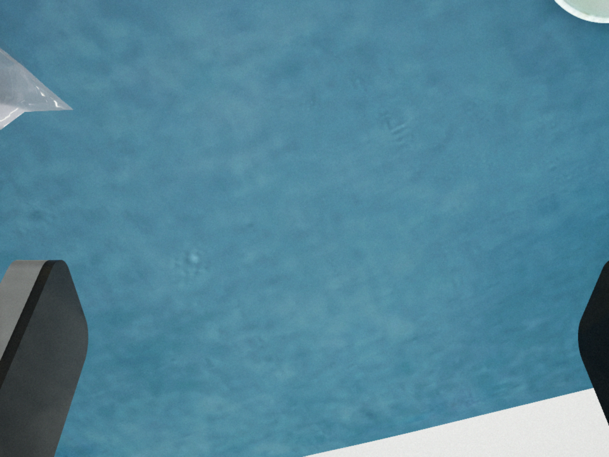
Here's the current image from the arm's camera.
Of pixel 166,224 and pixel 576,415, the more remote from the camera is pixel 576,415.
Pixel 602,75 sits thirty-two centimetres from the camera.
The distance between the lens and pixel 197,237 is thirty-nine centimetres.
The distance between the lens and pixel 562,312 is forty-four centimetres.
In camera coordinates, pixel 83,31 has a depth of thirty centimetres.
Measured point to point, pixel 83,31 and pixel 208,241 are fourteen centimetres apart.
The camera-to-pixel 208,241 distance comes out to thirty-nine centimetres.
